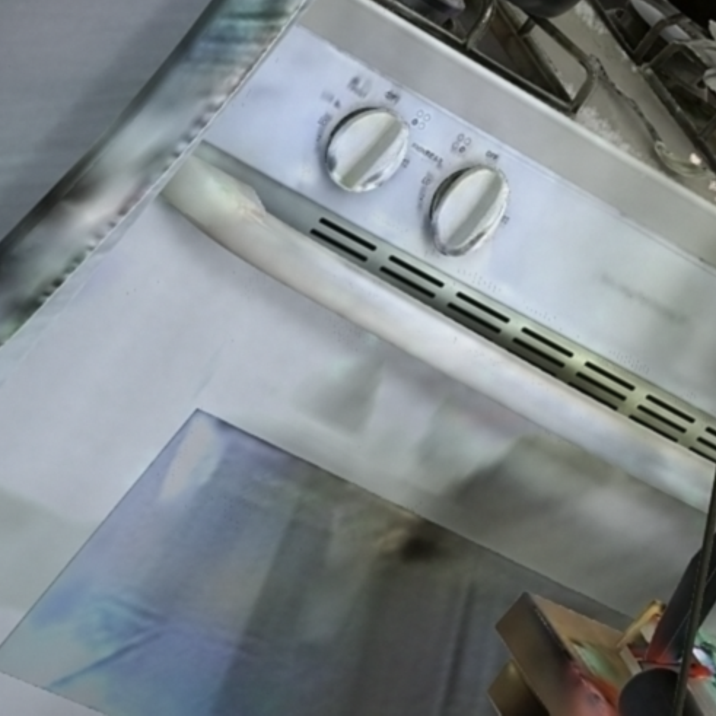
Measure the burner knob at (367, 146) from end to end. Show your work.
Physical span ~ 5.6 cm
Endpoints: (334, 179), (398, 116)
Span in the image = sqrt((398 - 334)**2 + (179 - 116)**2) = 90 px
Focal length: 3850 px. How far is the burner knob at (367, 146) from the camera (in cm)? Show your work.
Depth = focal length * physical span / span in the image = 3850 * 5.6 / 90 = 239.6 cm
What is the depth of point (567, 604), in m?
2.68
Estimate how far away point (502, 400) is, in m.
2.48
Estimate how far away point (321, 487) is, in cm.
252.8
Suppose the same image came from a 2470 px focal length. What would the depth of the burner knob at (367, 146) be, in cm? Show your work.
Depth = focal length * physical span / span in the image = 2470 * 5.6 / 90 = 153.7 cm
